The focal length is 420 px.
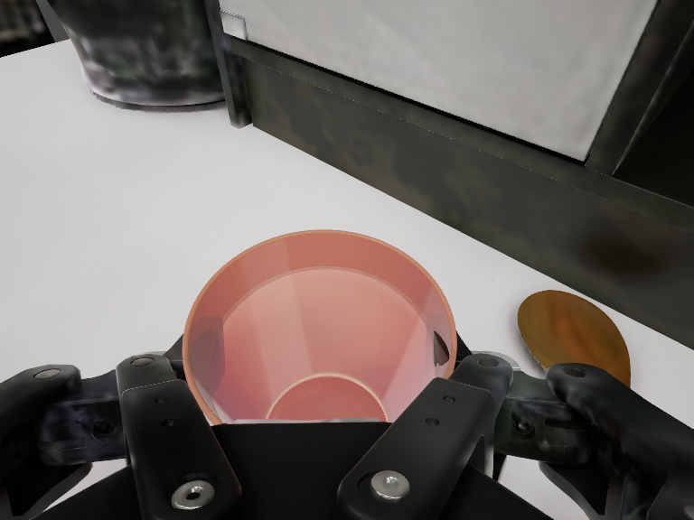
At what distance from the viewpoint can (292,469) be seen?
0.07m

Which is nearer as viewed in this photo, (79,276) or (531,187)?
(531,187)

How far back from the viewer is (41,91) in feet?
1.47

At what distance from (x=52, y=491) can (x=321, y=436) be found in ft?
0.21

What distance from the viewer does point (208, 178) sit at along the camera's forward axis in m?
0.34

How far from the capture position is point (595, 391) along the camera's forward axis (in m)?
0.09

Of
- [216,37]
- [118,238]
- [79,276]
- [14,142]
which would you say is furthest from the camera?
[14,142]

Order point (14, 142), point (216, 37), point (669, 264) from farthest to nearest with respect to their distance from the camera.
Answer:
point (14, 142) → point (216, 37) → point (669, 264)

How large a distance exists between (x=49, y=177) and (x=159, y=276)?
6.33 inches

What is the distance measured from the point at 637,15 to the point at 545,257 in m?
0.13

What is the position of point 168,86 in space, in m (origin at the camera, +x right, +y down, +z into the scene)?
(-0.166, -0.162, 0.395)

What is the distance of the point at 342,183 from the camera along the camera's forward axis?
1.082ft

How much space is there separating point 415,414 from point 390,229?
0.741ft

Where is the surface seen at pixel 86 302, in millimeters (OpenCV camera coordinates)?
(-152, 25, 247)

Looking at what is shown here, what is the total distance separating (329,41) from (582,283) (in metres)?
0.21

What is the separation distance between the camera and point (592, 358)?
0.21 metres

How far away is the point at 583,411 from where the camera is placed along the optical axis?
87 millimetres

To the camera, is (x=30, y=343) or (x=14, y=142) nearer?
(x=30, y=343)

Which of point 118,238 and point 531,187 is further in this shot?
point 118,238

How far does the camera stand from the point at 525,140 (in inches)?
8.43

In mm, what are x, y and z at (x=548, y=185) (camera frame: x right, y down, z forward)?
(109, -40, 228)

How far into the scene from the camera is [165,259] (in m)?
0.27

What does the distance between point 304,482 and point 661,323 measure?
0.787 ft
